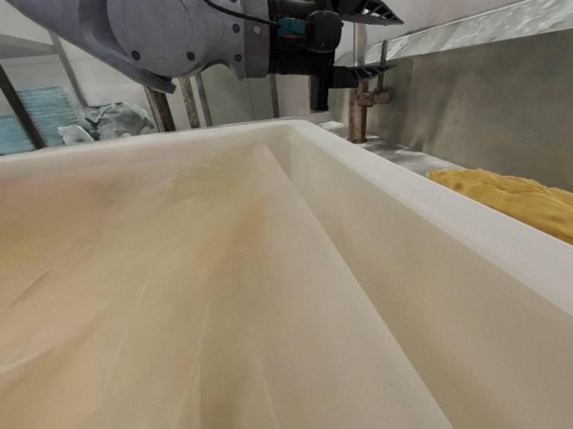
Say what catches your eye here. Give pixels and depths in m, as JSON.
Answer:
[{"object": "pole", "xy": [187, 99], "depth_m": 0.591}]

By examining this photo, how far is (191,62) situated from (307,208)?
0.694ft

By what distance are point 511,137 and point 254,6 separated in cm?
25.1

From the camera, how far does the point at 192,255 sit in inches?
3.56

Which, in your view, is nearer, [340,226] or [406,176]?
[406,176]

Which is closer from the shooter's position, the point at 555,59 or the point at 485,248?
the point at 485,248

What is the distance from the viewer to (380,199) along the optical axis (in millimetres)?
79

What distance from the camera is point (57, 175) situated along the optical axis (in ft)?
0.573

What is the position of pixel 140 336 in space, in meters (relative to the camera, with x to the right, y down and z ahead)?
(-0.039, 0.033, 0.065)

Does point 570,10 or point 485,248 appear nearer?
point 485,248

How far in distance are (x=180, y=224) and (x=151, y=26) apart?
186mm

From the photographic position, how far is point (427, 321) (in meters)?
0.064

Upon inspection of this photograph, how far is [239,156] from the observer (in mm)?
180

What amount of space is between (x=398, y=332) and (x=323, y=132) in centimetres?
12.4

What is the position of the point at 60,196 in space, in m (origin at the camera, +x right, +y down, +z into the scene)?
(-0.152, -0.012, 0.164)

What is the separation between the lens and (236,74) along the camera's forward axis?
25.8 cm

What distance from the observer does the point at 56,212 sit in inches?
6.09

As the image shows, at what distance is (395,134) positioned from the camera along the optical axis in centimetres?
35.6
